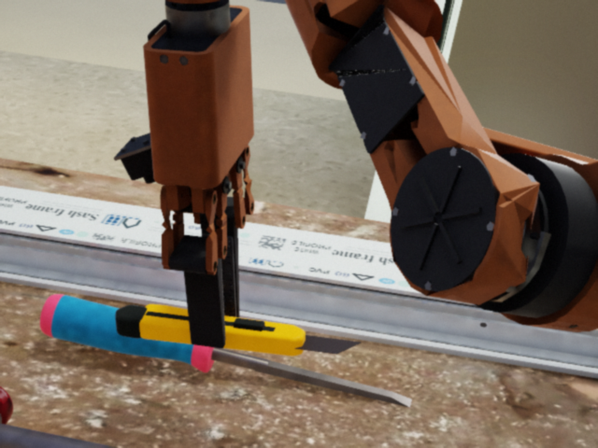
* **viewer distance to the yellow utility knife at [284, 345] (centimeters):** 77.2
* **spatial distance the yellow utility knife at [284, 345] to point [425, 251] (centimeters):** 31.9
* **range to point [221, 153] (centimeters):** 69.7
